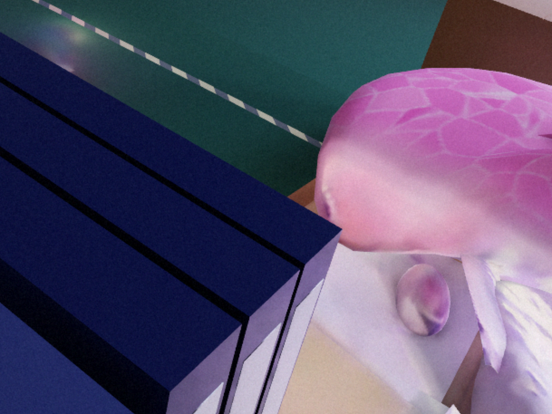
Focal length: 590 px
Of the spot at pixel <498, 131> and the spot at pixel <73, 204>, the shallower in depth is the spot at pixel <73, 204>.
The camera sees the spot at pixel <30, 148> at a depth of 7 inches.
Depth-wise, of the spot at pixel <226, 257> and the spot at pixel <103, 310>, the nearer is the spot at pixel <103, 310>.
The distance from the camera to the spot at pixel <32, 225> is 6 inches.
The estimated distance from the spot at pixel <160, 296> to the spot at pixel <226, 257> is 1 inch.
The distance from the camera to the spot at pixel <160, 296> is 6 inches.
